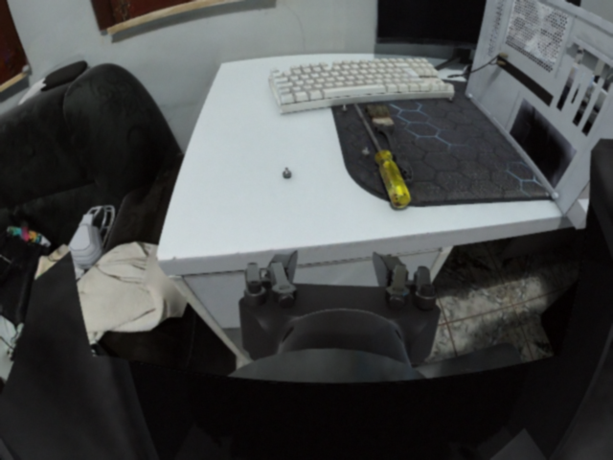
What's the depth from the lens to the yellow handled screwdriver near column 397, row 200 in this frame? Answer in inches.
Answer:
12.3 in
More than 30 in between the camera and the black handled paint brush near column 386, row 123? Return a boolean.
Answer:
False
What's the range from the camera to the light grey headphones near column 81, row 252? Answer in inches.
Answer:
21.4 in
